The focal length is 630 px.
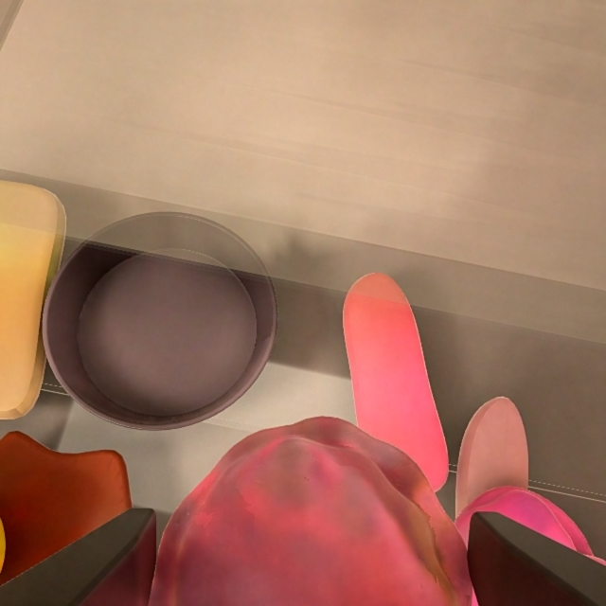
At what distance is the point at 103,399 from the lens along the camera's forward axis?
7.25 inches

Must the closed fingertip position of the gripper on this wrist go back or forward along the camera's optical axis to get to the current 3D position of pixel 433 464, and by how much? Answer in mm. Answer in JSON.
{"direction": "forward", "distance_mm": 74}

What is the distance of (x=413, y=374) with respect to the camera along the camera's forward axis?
0.19 metres

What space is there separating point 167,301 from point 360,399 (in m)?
0.07

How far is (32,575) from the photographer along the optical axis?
74 mm

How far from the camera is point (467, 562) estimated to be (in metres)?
0.10

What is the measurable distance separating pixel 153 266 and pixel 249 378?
2.07 inches

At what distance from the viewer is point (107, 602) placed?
0.252 ft

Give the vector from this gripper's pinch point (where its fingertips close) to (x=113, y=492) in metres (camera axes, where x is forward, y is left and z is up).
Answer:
(0.068, 0.053, -0.013)

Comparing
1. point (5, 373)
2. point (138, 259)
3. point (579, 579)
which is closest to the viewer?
point (579, 579)

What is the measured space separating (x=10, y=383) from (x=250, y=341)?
0.07 m

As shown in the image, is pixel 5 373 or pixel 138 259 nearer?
pixel 5 373

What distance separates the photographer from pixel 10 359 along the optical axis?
179 millimetres

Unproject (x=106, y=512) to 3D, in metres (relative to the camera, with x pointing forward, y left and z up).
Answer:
(0.170, 0.053, -0.057)

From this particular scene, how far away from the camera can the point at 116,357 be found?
0.19 meters

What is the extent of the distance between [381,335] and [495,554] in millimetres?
103

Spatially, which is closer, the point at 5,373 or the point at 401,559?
the point at 401,559

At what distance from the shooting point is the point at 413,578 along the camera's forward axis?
9.4cm

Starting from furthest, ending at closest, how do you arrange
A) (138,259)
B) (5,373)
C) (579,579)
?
(138,259) → (5,373) → (579,579)

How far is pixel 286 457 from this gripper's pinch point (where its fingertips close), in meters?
0.01

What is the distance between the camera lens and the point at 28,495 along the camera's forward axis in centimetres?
16.9

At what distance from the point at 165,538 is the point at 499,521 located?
5.4cm

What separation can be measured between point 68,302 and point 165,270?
0.102ft

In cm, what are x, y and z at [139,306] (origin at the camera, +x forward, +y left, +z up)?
(19.8, 5.1, -0.1)

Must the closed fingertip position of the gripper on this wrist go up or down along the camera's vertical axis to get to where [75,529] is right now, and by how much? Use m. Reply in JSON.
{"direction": "down", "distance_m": 0.020}

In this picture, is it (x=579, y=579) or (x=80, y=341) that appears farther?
(x=80, y=341)

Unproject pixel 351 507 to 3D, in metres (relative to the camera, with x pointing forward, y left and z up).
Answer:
(0.098, -0.008, -0.032)
